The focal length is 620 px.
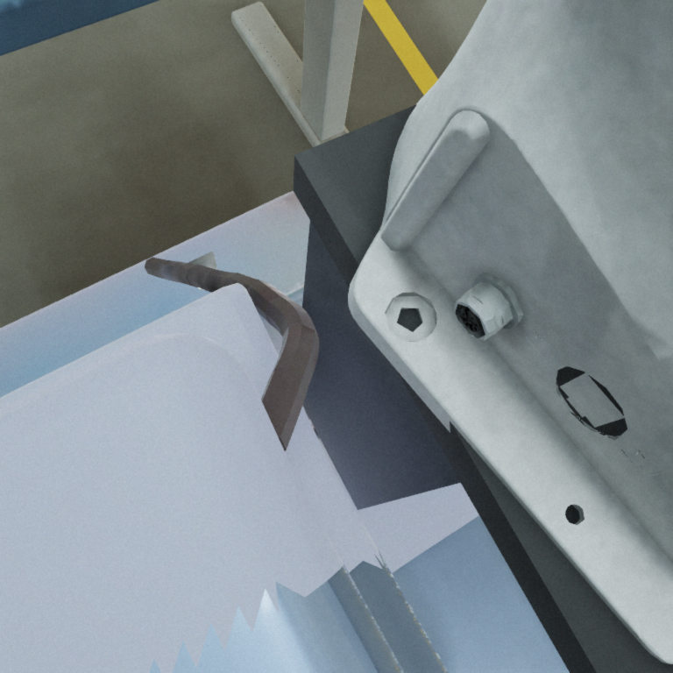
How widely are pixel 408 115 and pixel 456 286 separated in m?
0.076

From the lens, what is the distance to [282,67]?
1.175m

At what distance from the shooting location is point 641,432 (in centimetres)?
15.5

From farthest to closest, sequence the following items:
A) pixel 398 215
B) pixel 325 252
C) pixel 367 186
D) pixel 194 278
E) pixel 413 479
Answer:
1. pixel 194 278
2. pixel 413 479
3. pixel 325 252
4. pixel 367 186
5. pixel 398 215

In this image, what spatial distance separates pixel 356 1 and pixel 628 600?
863 mm

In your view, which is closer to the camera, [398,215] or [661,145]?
[661,145]

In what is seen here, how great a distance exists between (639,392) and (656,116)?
0.065 m

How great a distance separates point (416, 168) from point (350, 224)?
0.046 m

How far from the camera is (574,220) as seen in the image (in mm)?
131

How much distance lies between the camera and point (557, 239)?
0.454 feet

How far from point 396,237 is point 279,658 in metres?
0.126

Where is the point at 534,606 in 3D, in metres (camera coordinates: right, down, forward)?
(0.064, 0.088, 0.200)

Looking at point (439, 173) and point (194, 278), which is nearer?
point (439, 173)

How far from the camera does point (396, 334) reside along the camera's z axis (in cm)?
20.0

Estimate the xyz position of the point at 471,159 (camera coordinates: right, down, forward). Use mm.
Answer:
(32, -42, 146)

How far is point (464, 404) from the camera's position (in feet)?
0.634

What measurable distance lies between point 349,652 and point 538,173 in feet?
0.443

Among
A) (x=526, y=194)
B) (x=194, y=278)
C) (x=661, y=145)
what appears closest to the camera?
(x=661, y=145)

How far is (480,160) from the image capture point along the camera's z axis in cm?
14.5

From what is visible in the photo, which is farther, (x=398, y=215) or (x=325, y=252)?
(x=325, y=252)

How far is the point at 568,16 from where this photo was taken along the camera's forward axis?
119mm

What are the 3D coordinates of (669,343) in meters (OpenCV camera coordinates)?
(0.070, 0.002, 0.131)

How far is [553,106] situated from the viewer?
0.415 ft
